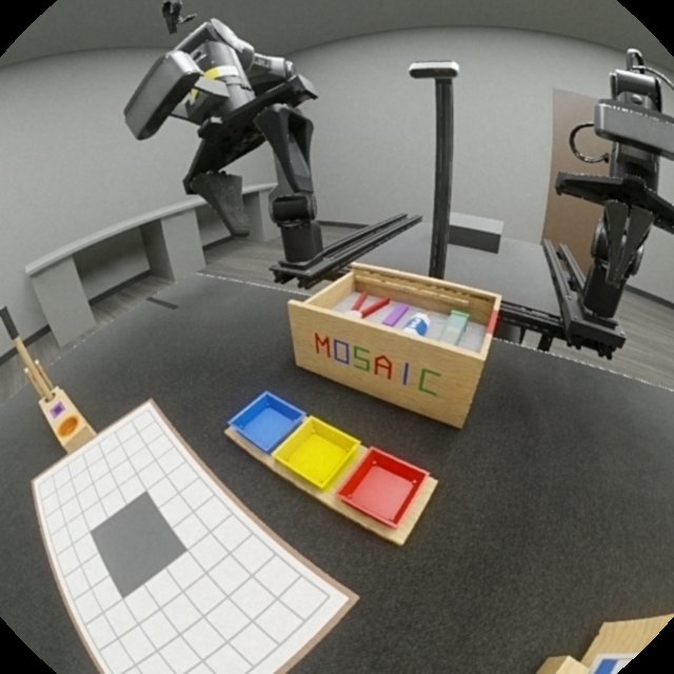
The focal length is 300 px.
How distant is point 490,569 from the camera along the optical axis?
0.168 metres

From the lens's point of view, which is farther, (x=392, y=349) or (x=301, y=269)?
(x=301, y=269)

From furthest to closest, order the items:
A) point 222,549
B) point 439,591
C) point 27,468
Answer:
point 27,468 → point 439,591 → point 222,549

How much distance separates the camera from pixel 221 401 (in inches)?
13.64

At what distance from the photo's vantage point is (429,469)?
0.853 feet

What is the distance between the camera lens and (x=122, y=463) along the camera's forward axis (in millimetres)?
157

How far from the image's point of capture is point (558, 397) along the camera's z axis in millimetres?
316

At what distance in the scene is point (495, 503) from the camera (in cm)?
21.8

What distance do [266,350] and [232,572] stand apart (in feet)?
1.125

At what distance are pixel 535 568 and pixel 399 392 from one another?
0.229 meters

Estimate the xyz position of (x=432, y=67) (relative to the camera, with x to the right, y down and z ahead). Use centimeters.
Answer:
(16.2, -45.6, 34.9)

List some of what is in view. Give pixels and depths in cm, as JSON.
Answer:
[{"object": "blue dish", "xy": [266, 413], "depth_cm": 31.5}, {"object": "stick", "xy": [24, 356], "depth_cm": 22.5}, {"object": "yellow dish", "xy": [306, 454], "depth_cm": 27.0}, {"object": "rack", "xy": [68, 437], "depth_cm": 21.9}, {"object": "red dish", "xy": [387, 483], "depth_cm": 23.9}]

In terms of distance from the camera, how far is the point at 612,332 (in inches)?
14.88

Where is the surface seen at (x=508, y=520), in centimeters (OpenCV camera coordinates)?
(15.1, 16.2, 20.1)

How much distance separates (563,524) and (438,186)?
573 mm

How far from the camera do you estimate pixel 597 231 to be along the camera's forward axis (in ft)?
1.148

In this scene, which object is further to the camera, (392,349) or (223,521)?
(392,349)

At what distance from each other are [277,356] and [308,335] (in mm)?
86
